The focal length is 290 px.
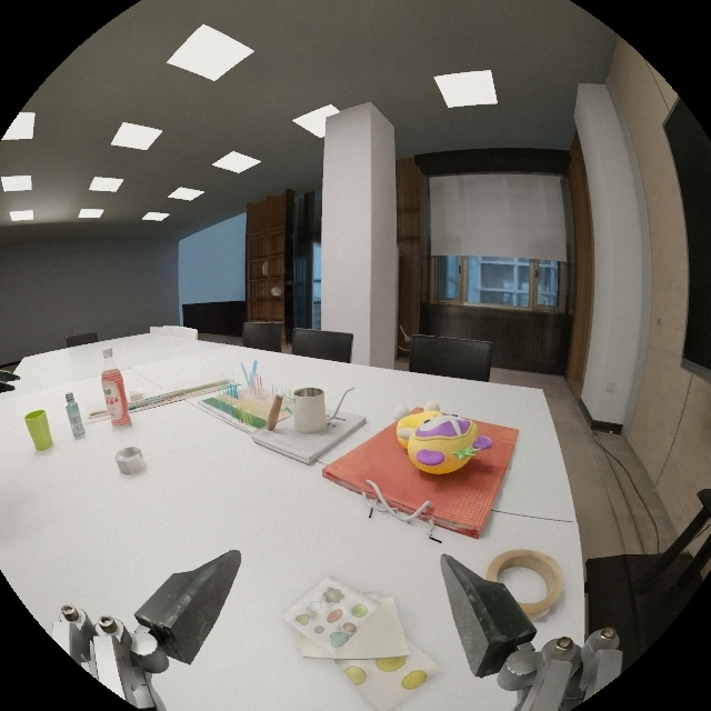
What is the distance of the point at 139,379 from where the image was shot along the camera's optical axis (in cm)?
102.3

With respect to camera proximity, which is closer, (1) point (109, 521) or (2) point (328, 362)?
(1) point (109, 521)

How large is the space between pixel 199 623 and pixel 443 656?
26.7 cm

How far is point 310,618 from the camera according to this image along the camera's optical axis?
20.0 centimetres

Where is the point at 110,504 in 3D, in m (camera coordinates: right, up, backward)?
(-0.421, -0.257, -0.315)

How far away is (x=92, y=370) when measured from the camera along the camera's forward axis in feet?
3.696

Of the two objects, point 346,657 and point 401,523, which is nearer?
point 346,657

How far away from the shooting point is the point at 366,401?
2.842 feet

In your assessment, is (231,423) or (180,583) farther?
(231,423)

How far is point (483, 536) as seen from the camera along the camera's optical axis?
0.321 m

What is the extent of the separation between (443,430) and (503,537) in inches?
7.71

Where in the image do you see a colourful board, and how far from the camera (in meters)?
[240,411], 0.672 meters

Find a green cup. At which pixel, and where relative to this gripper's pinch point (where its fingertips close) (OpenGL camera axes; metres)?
[40, 422], offset (-0.773, -0.077, -0.274)

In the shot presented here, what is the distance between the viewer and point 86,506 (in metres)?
0.288

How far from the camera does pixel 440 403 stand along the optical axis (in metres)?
0.837

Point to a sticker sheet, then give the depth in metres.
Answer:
(392,671), 0.142 metres

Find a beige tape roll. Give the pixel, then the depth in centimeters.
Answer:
[538,609], 16.7 centimeters

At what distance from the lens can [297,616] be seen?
7.92 inches

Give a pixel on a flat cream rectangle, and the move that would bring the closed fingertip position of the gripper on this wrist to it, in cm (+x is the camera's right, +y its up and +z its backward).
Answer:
(370,634), offset (2.2, -18.2, -7.7)

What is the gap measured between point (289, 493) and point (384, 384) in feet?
2.120

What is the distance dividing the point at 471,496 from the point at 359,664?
31.0 cm

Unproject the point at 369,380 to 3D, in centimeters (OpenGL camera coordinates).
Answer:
(5.3, -9.5, -108.4)
